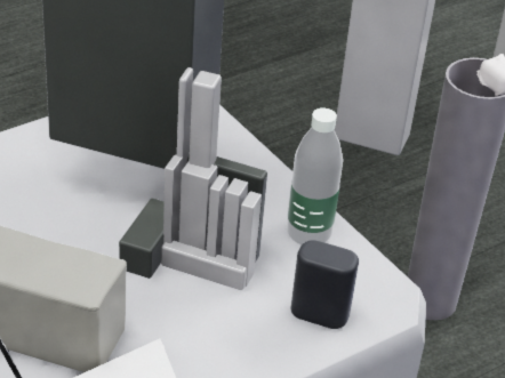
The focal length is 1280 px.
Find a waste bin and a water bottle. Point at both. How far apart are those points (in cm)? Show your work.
Waste bin: pixel (441, 257), depth ≈ 226.6 cm
Water bottle: pixel (322, 187), depth ≈ 163.0 cm
Offset in the image plane ≈ 26.9 cm
Depth offset = 226.6 - 163.0 = 63.6 cm
Distance = sqrt(offset in the image plane^2 + depth offset^2) = sqrt(26.9^2 + 63.6^2) = 69.1 cm
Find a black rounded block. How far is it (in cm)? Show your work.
Location: (337, 272)
Opposite edges: (316, 324), (330, 244)
Apparent span = sqrt((330 - 316)^2 + (324 - 244)^2) = 81 px
True span ≈ 10.5 cm
Distance = focal length * true span / apparent span = 1280 * 10.5 / 81 = 165.9 cm
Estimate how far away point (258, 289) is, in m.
1.64
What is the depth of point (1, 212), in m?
1.72
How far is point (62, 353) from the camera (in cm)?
150.6
